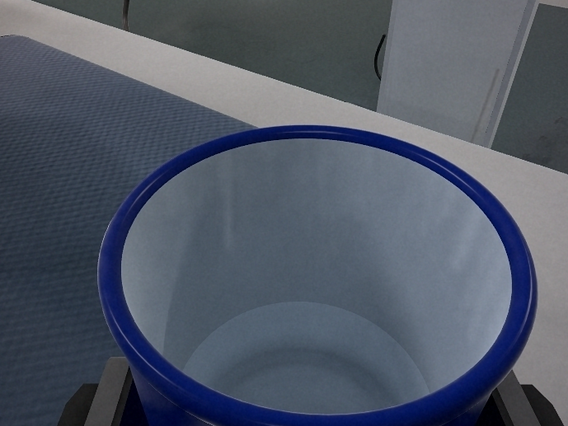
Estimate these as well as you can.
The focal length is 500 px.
Operator: Depth check: is the spot at (358,390) in front of the spot at (474,37) from the camera's point of view? Answer yes or no.
Robot: Yes
Operator: Of the blue cup at (325,342) and the spot at (177,360), which sits deeper in the scene?
Robot: The blue cup at (325,342)
Operator: what depth is the spot at (353,113) at
Robot: 418 mm
Operator: For this image, determine the depth of the spot at (224,330).
Robot: 145 mm
Operator: Using depth, how far is the blue cup at (325,342) from the spot at (358,390)?
Robot: 18 mm
Operator: Which sits closer to the camera, the spot at (68,409) or the spot at (170,126), in this frame?
Robot: The spot at (68,409)
